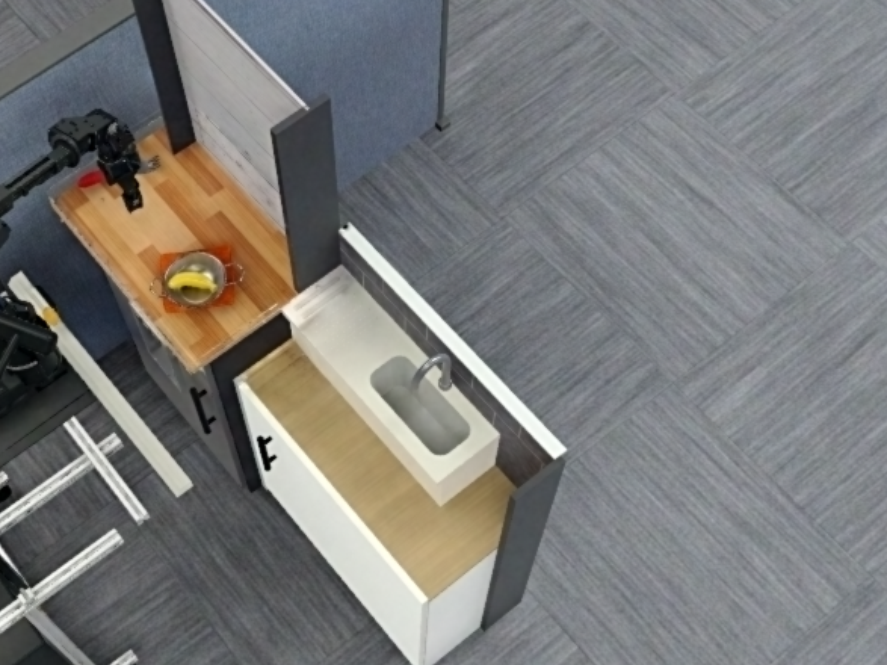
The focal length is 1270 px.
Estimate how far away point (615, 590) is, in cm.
232.4
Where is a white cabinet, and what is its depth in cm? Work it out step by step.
Location: (369, 562)
Endpoints: (248, 421), (424, 637)
Span in the image = √((424 − 248)² + (637 − 421)²) = 279 px
Physical span ≈ 46.5 cm
Distance from the camera = focal length × physical span ÷ span in the image = 1270 × 46.5 ÷ 279 = 211.7 cm
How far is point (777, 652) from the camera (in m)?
2.256
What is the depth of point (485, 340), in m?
2.562
